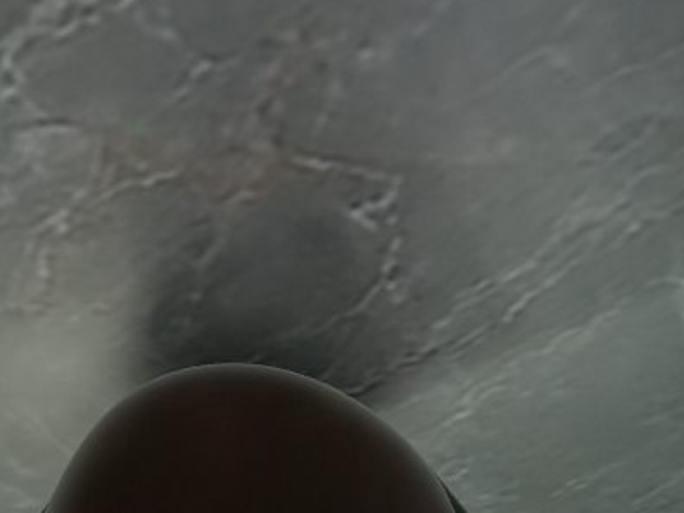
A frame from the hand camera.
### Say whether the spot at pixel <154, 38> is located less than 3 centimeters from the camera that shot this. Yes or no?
no

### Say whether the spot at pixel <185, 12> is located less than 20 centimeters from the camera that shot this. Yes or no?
yes

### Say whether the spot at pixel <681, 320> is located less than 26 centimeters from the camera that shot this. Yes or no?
yes

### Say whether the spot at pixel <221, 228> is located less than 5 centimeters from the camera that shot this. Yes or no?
no

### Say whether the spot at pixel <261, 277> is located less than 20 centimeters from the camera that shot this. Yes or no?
yes

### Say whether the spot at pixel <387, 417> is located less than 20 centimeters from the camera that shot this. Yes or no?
yes

